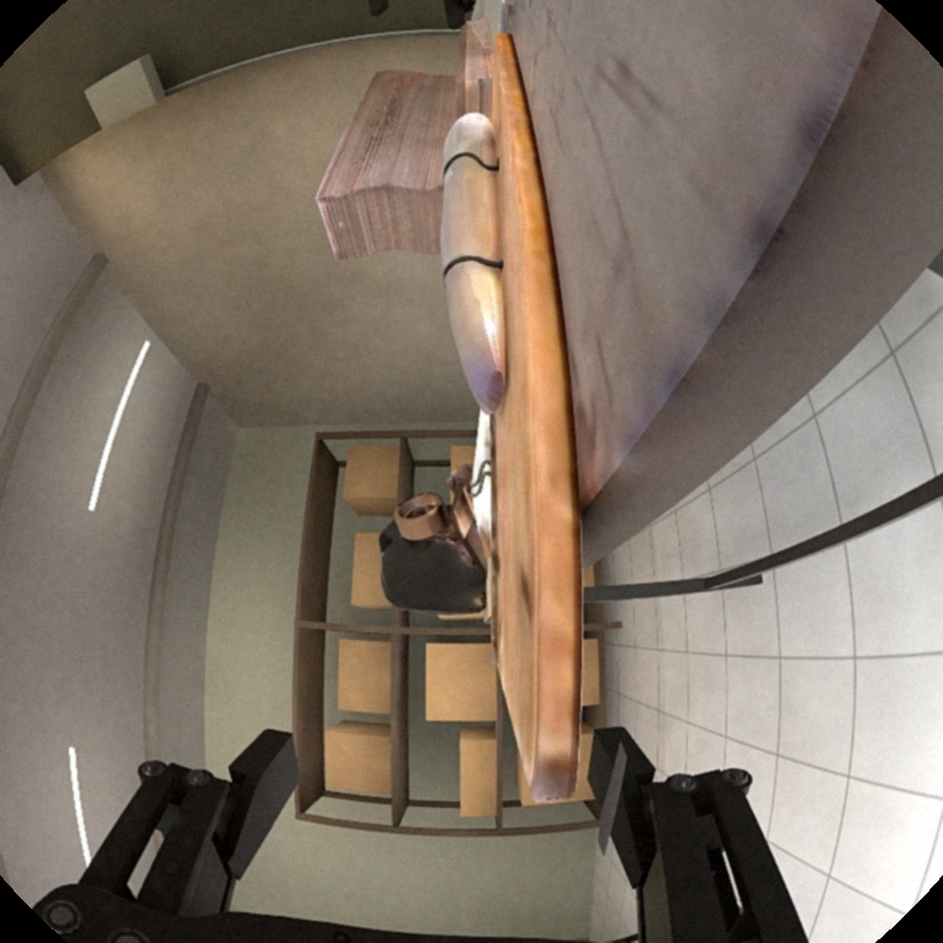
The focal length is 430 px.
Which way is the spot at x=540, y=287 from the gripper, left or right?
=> right
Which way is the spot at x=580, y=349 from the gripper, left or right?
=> right
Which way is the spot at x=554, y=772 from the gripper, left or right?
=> right
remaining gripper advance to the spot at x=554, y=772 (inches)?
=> 1.3 in
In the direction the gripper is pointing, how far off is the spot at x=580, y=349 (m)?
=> 0.042 m
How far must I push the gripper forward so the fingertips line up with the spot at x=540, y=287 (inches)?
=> 2.5 in
